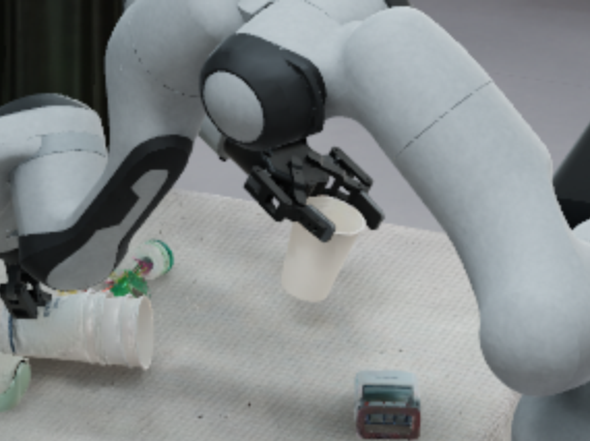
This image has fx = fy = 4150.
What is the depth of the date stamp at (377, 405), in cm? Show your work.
True size ≈ 6.5 cm
Endpoints: (354, 405), (419, 405)
Apparent size = 419 - 354 = 65 px
Depth = focal length * true size / apparent size = 4150 * 6.5 / 65 = 415.0 cm
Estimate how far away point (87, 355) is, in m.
4.13
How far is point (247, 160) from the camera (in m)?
4.22
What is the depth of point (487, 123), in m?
3.47
